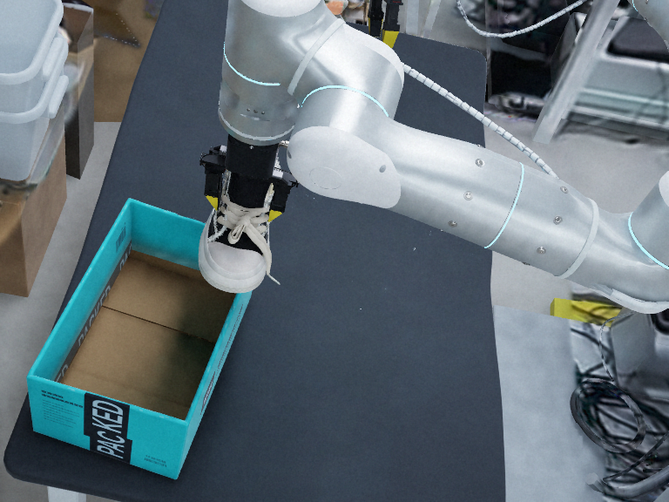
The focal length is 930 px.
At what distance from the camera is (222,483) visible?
4.366ft

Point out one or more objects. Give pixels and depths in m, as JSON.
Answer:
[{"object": "turquoise shoebox", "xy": [152, 376], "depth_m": 1.416}]

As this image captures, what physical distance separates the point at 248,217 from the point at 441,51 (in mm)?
973

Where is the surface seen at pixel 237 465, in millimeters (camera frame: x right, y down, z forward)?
(-141, 311, 1353)

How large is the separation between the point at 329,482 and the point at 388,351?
0.859 feet

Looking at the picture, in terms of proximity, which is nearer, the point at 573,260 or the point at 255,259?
the point at 573,260

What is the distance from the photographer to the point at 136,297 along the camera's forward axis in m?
1.50

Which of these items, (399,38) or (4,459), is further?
(399,38)

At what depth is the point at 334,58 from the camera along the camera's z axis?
98.7 cm

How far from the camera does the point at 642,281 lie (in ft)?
3.35

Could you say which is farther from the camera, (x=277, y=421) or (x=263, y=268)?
(x=277, y=421)

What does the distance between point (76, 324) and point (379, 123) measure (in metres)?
0.61

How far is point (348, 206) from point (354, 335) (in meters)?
0.29

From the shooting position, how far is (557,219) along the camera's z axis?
981mm

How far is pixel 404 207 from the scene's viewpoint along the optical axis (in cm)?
99.1

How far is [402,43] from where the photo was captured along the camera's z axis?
2.09 m

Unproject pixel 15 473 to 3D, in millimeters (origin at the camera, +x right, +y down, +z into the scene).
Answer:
(-441, 307, 1289)

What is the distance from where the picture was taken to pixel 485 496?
1.40m
